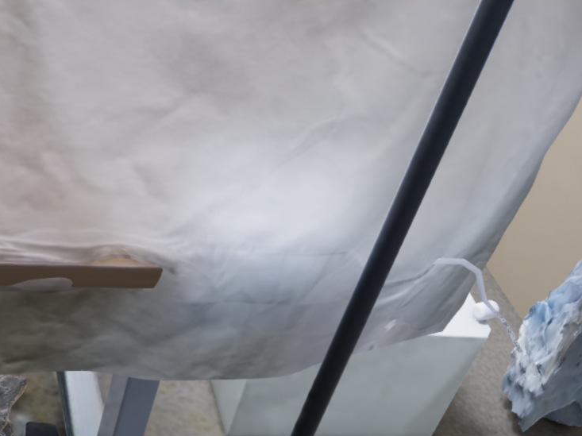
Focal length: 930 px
Query: So which is further, the spot at 13,268 or the spot at 331,395? Reply in plain English.
Result: When the spot at 13,268 and the spot at 331,395 are compared by camera distance, the farther is the spot at 331,395.
Query: Is it the spot at 302,223 or the spot at 24,125 that's closer to the camera? Reply in plain English.
Result: Of the spot at 302,223 and the spot at 24,125, the lower depth value goes to the spot at 24,125.
Query: what is distance of the spot at 333,289 to the camera
Report lengths in centimeters. Reply in plain English.
Result: The camera's distance to the spot at 333,289 comes out to 85.2 cm.
Query: Could you estimate how far the spot at 413,141 is from the camera in centimeters? Reply in plain English.
Result: The camera is separated from the spot at 413,141 by 77.7 cm.
